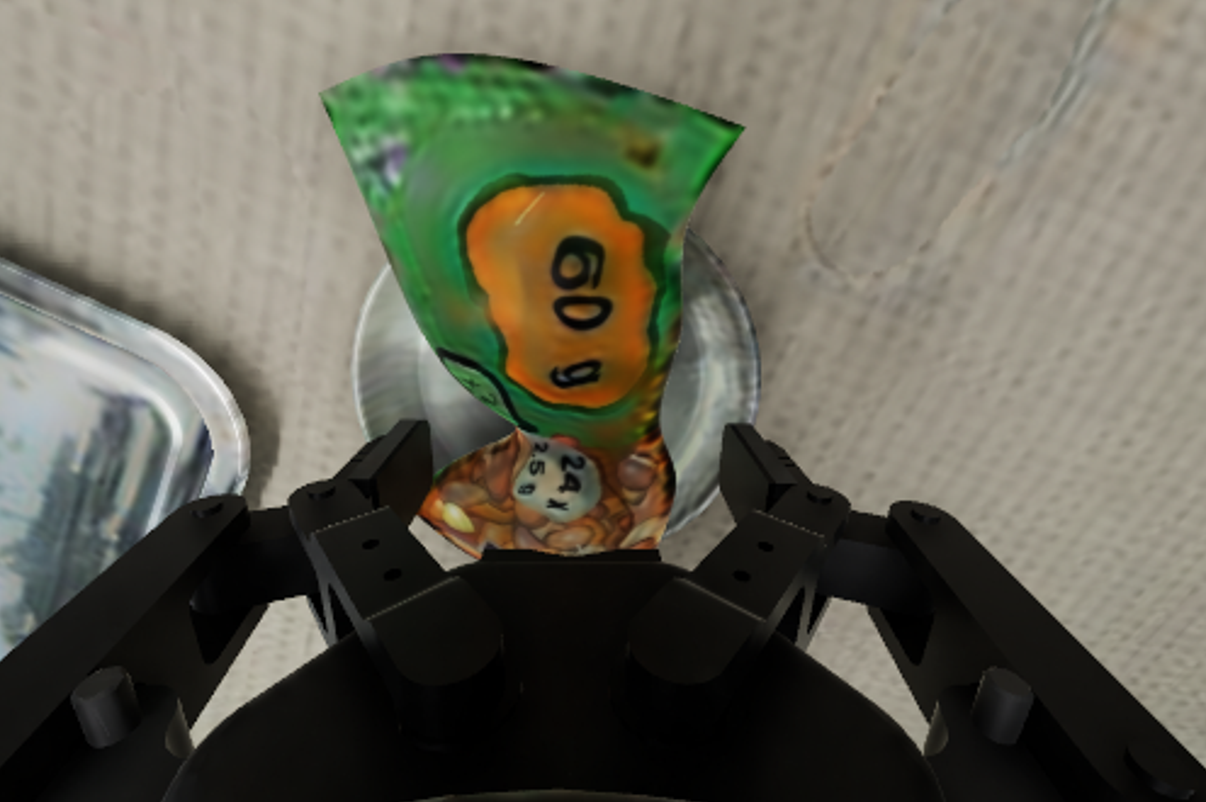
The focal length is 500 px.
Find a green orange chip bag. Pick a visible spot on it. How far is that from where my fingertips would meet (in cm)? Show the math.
Where the fingertips would meet: pixel (577, 443), depth ~ 15.3 cm
Green orange chip bag: pixel (526, 270), depth ~ 12.8 cm
Forward = object depth - fingertip depth = 12.8 - 15.3 = -2.5 cm
Right of the fingertips ~ -1.2 cm
Down from the fingertips ~ -4.7 cm
Distance = sqrt(forward**2 + right**2 + down**2) = sqrt((-2.5)**2 + (-1.2)**2 + (-4.7)**2) = 5.5 cm
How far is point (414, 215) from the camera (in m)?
0.127
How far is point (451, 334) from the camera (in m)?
0.137
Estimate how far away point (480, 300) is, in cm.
13.2
